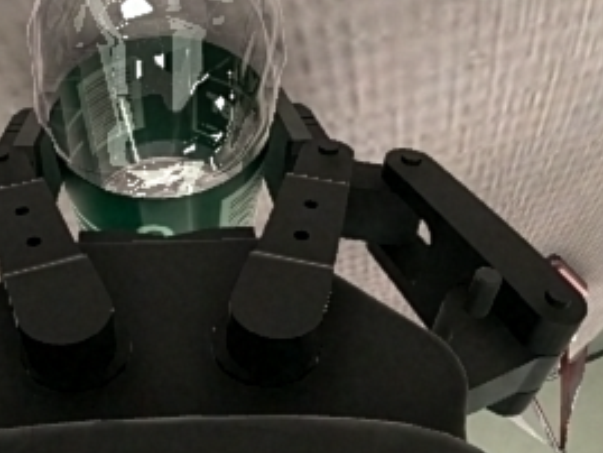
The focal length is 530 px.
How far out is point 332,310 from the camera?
3.10 inches

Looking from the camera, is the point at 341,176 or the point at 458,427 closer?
the point at 458,427

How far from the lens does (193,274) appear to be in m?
0.081

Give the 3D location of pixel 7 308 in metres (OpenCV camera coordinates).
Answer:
(-0.041, 0.014, 0.068)

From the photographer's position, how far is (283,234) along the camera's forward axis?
0.082 metres

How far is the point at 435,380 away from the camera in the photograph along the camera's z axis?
0.070 m

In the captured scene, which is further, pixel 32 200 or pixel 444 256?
pixel 444 256

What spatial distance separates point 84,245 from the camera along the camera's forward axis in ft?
0.271

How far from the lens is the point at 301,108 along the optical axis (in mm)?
147

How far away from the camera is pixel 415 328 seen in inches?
3.06

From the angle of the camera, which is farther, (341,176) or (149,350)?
(341,176)

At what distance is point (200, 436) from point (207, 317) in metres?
0.044

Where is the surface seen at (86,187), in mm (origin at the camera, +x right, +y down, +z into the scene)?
(-50, -8, 115)

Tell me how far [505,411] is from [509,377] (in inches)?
0.56

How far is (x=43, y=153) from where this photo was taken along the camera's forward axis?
111 mm

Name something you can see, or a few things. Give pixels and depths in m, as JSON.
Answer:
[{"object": "clear water bottle", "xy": [113, 25], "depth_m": 0.079}]

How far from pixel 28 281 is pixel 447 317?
0.220 ft

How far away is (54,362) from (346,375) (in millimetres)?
37
